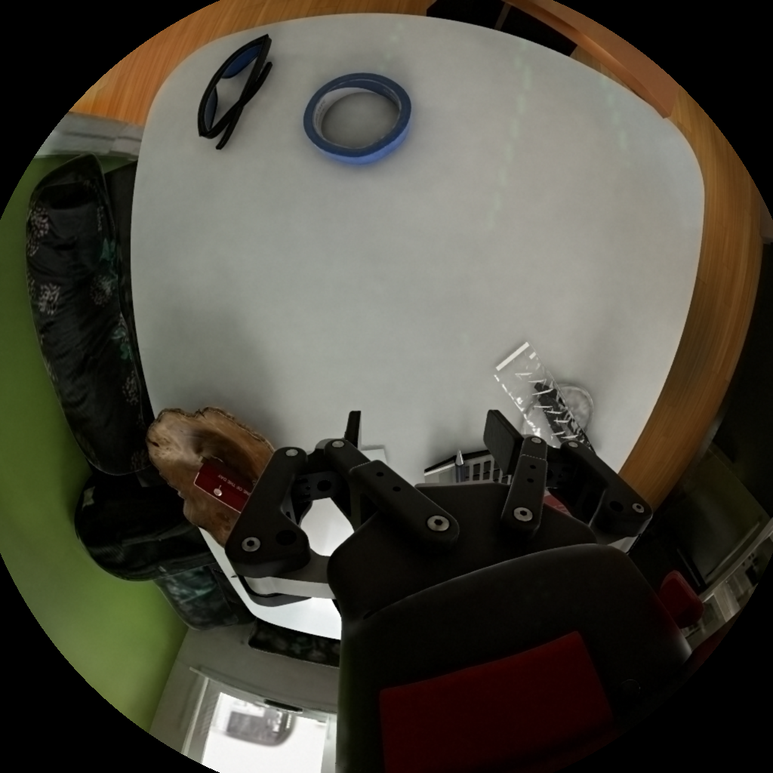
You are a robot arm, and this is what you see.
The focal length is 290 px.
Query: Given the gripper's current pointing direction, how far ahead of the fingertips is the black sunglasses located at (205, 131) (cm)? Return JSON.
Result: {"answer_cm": 9.7}
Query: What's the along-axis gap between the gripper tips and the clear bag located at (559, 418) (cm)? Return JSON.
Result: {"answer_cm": 10.8}
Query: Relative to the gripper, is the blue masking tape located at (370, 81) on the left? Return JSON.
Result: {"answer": true}
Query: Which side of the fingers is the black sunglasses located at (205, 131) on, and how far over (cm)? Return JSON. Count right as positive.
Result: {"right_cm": -20.0}
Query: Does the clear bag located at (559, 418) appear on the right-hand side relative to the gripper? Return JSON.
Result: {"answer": true}
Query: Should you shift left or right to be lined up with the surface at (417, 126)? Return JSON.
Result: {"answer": "right"}
